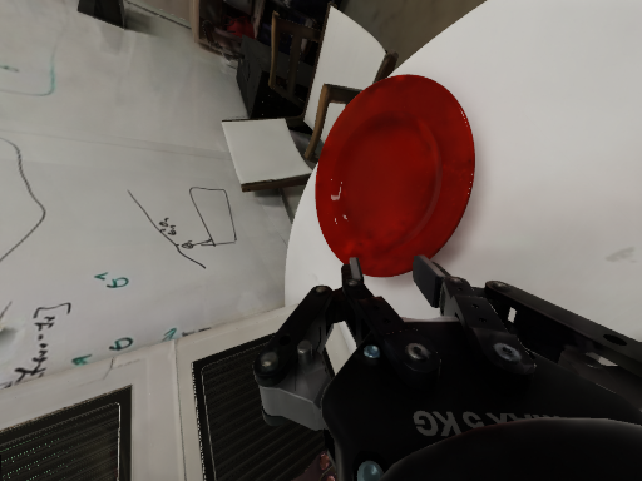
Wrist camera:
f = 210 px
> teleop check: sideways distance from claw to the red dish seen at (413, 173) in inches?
Right: 2.5 inches.
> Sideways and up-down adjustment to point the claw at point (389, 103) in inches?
Right: 1.2 inches / up: 6.2 inches.
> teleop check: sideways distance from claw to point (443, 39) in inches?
Right: 3.1 inches.
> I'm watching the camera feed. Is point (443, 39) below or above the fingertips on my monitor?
Above.
